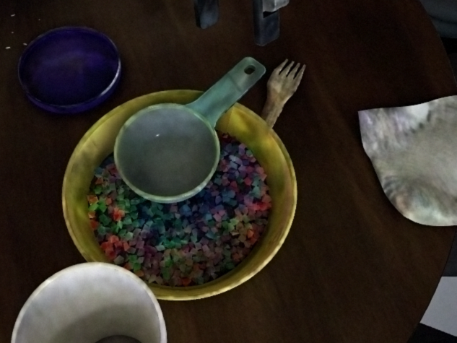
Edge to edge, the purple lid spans 4.0 in.
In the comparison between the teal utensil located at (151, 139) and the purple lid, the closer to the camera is the teal utensil.
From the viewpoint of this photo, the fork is 22.6 in away.
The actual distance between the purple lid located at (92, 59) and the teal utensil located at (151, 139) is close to 5.8 in.
